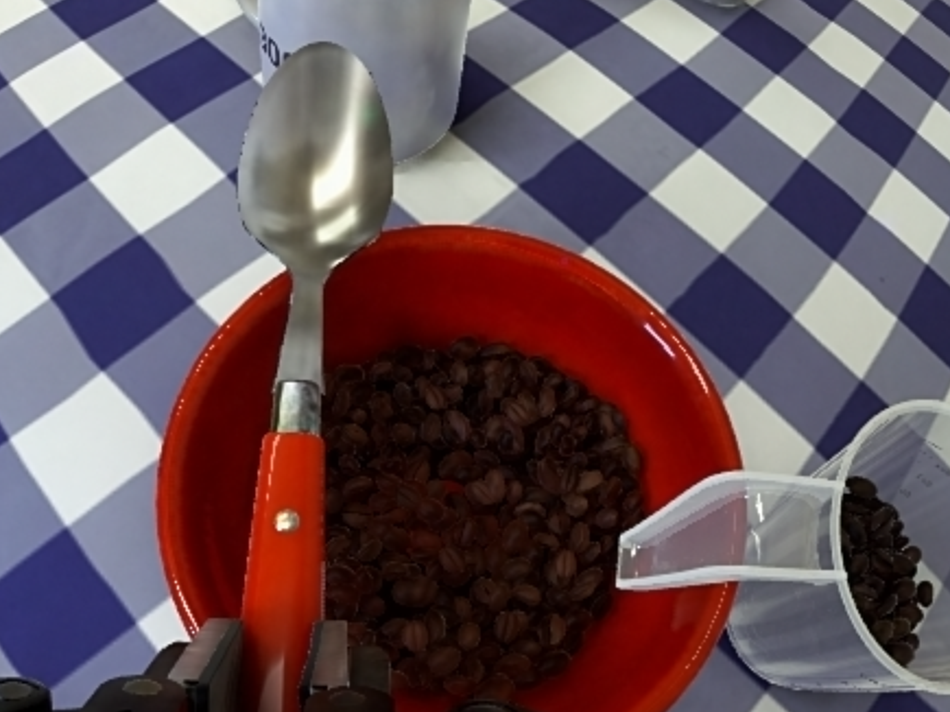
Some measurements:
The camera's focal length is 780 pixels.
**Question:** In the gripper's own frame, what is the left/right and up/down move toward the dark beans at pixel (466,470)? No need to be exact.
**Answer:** Right 5 cm, then up 3 cm

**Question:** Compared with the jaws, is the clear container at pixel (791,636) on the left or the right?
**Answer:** Right

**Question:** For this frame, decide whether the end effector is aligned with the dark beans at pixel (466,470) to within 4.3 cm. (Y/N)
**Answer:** N

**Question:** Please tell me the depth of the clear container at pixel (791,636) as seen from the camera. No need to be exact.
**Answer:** 18 cm

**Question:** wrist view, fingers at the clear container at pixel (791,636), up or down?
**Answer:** Down

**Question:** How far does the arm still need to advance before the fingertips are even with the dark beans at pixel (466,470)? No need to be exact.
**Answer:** 10 cm

